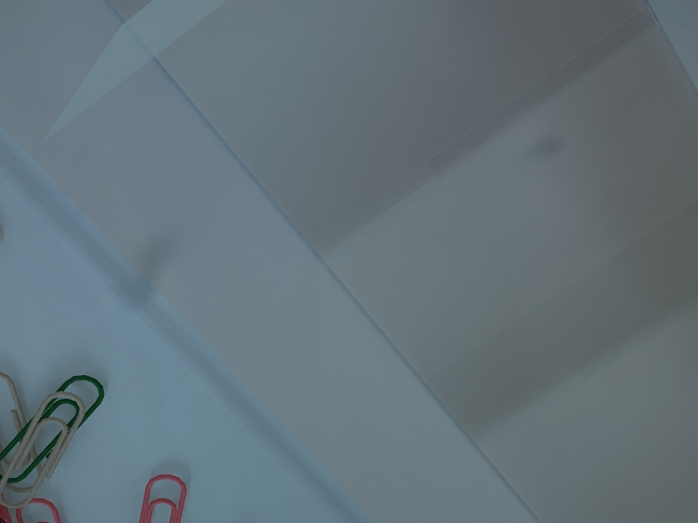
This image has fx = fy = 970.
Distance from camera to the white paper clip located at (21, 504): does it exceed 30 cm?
Nope

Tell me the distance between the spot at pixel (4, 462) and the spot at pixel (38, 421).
~1.4 cm

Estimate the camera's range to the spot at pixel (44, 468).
~18.8 cm

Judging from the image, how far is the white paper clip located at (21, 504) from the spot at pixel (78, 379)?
~2.9 cm

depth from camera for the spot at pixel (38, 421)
~18.4 cm

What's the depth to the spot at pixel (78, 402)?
~18.4 cm

